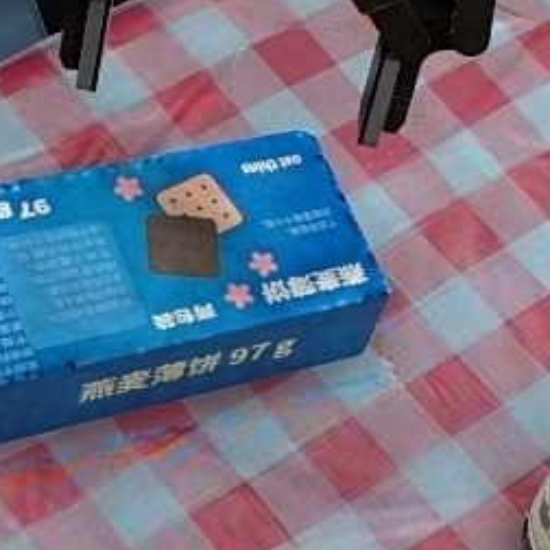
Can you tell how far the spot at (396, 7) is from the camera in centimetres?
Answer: 72.5 centimetres
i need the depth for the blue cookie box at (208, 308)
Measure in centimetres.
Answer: 97.1 centimetres
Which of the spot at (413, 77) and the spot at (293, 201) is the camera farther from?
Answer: the spot at (293, 201)
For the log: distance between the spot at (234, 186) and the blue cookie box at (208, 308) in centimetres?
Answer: 6.6 centimetres
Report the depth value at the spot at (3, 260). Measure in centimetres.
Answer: 96.3 centimetres
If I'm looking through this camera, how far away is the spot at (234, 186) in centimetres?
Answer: 101.2 centimetres
